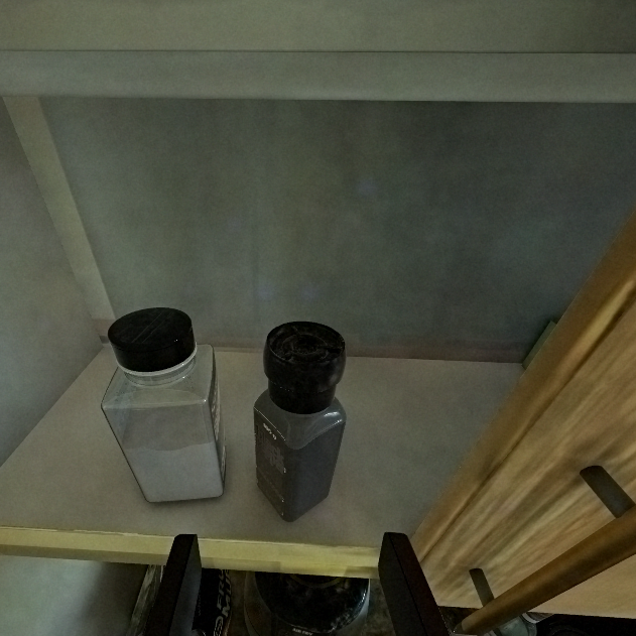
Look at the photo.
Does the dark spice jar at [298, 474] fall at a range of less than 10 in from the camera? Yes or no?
Yes.
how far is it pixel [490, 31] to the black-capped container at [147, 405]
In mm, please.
Just about 234 mm.
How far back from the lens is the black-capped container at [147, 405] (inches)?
Somewhere near 7.0 in.
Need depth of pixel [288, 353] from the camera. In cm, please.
About 17.8 cm from the camera.
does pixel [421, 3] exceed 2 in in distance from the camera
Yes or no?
Yes.
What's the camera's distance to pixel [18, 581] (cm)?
It's roughly 24.3 cm from the lens.
